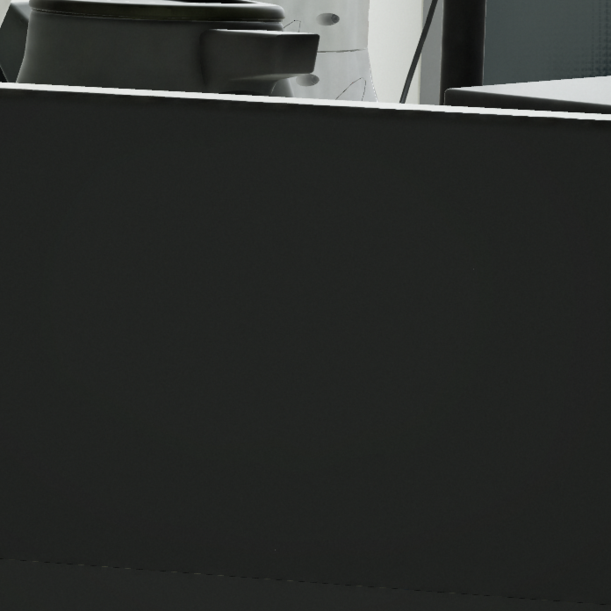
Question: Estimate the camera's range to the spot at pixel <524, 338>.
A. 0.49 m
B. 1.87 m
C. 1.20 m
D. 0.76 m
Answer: C

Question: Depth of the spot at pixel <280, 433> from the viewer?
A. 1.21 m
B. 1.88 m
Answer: A

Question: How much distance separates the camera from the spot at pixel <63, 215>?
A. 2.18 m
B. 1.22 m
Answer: B

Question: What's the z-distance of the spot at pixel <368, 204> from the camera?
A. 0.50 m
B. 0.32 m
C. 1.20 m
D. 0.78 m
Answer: C

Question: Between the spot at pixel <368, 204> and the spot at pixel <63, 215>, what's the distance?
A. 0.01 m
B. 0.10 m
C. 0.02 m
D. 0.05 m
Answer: B

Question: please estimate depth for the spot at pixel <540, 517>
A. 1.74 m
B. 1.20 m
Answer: B

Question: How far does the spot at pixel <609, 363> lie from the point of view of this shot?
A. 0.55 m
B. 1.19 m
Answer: B

